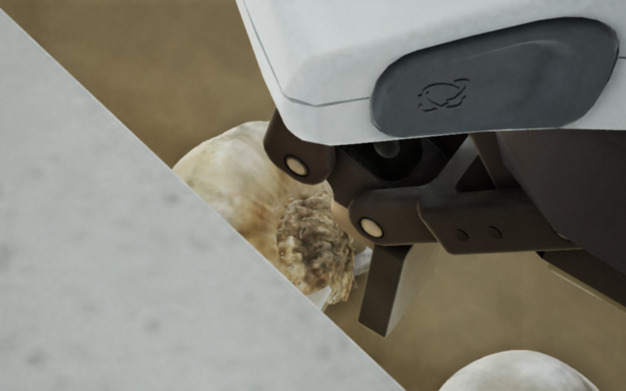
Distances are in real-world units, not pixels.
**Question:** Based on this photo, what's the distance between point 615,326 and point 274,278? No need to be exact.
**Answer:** about 22 cm

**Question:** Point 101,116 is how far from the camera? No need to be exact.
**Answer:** about 36 cm

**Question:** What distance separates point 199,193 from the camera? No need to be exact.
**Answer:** about 52 cm

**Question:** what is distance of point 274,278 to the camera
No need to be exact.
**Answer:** about 35 cm

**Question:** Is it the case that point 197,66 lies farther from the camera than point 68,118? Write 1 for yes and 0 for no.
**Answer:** 1

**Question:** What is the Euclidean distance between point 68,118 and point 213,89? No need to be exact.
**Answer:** about 22 cm

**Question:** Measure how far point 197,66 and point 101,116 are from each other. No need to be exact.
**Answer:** about 22 cm

